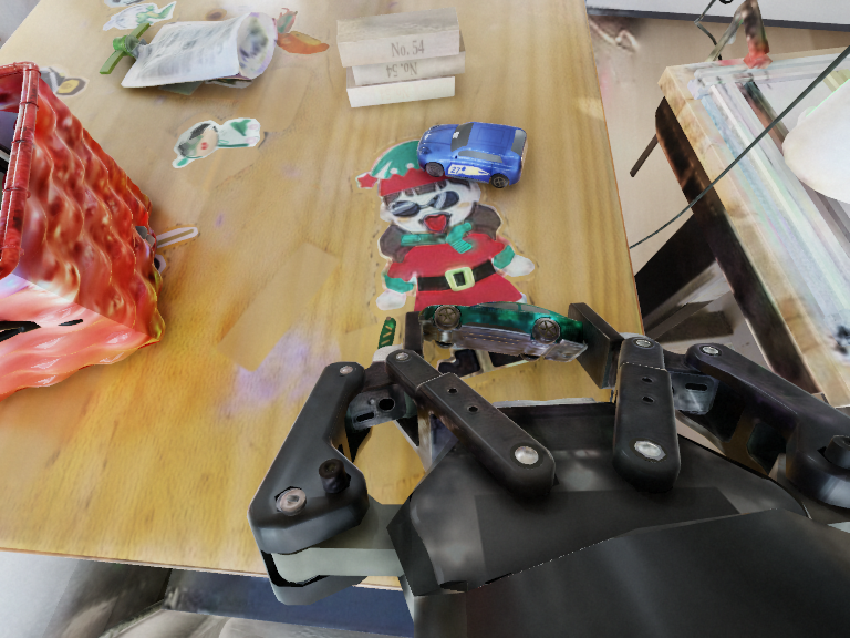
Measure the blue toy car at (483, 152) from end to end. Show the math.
Actual size ≈ 6.7 cm
Opposite edges: (418, 141), (524, 160)
Apparent size = √((524 − 418)² + (160 − 141)²) = 108 px
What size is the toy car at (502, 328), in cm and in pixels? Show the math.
Actual size ≈ 6.9 cm
Opposite edges: (418, 316), (587, 341)
Apparent size = √((587 − 418)² + (341 − 316)²) = 171 px
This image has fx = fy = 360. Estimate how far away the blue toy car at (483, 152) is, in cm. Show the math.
Depth = focal length × actual size ÷ apparent size = 360 × 6.7 ÷ 108 = 22.3 cm
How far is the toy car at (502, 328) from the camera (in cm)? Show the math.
Depth = focal length × actual size ÷ apparent size = 360 × 6.9 ÷ 171 = 14.5 cm
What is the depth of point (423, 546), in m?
0.065
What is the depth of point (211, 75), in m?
0.260
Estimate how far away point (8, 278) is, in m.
0.119
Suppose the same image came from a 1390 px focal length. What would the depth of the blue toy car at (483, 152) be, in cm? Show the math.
Depth = focal length × actual size ÷ apparent size = 1390 × 6.7 ÷ 108 = 86.2 cm
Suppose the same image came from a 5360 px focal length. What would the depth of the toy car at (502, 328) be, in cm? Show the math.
Depth = focal length × actual size ÷ apparent size = 5360 × 6.9 ÷ 171 = 216.3 cm
